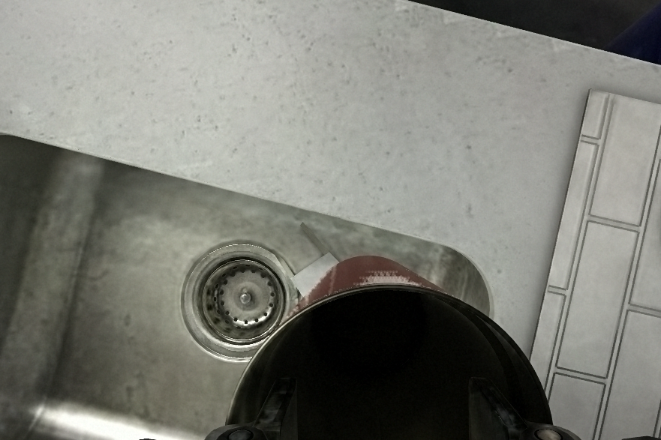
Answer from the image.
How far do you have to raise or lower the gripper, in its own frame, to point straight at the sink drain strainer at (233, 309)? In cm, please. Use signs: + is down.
4.5
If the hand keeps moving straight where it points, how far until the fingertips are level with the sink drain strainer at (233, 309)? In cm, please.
33.3
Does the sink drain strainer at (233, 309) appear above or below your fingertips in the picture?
above
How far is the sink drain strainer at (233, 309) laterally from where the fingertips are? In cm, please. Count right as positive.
-13.5
